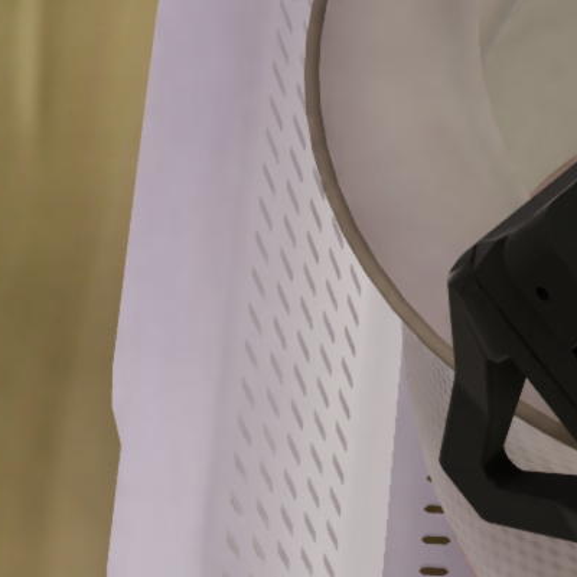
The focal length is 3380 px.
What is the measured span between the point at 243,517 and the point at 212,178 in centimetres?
6.5

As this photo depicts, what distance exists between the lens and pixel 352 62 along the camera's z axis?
2.077ft

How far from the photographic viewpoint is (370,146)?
0.622 metres

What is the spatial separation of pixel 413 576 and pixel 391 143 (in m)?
0.119

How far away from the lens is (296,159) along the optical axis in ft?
2.232

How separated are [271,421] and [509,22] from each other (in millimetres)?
125

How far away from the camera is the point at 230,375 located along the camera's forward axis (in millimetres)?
618

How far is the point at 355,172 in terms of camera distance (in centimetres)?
62.0

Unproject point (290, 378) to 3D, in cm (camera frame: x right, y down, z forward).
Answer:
(0.0, 1.8, 66.2)

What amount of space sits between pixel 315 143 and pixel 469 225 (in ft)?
0.117

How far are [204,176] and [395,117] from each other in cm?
3.9

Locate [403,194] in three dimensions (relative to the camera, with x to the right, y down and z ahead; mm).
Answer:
(21, -17, 615)

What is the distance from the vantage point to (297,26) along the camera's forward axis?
2.264 ft

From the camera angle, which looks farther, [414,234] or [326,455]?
[326,455]

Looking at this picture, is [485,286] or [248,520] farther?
[248,520]

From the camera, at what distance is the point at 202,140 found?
2.100 ft

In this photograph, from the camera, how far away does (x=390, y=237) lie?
0.611 m

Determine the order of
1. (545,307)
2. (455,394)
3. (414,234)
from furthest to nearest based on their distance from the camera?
(414,234)
(455,394)
(545,307)

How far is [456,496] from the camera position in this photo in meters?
0.669

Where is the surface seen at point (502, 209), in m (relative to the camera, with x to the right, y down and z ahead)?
(0.039, -0.014, 0.609)

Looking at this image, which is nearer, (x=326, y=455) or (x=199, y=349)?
(x=199, y=349)

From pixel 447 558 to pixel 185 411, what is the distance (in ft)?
0.382

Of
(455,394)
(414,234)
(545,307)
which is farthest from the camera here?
(414,234)
